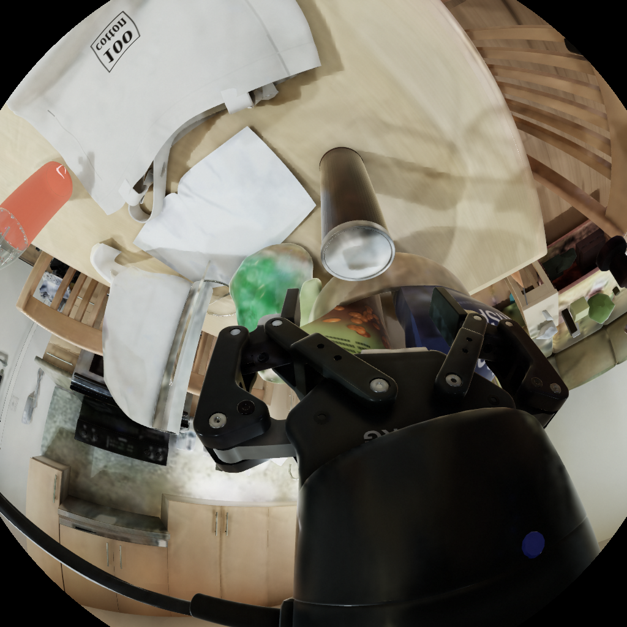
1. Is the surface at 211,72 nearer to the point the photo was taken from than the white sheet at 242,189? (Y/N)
Y
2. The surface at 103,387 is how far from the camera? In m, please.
1.010
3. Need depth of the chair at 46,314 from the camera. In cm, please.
43.8
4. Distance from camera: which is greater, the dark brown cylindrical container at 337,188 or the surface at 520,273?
surface at 520,273
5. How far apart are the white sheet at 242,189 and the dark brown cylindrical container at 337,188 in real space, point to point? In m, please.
0.166
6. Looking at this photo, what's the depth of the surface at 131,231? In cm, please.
35.0
